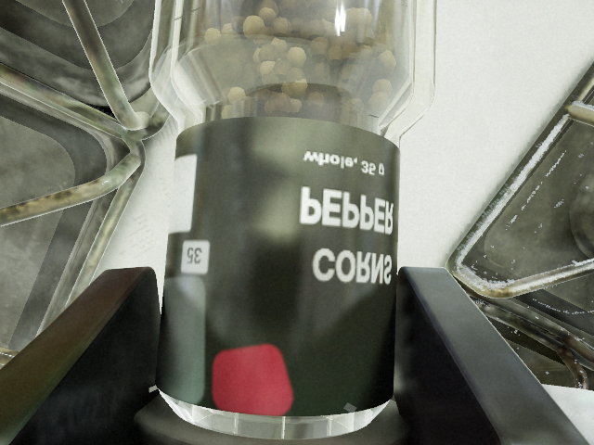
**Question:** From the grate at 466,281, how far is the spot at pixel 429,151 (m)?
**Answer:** 0.074 meters

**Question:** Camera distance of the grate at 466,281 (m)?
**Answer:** 0.248 meters

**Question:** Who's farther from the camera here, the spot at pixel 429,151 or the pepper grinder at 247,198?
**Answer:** the spot at pixel 429,151

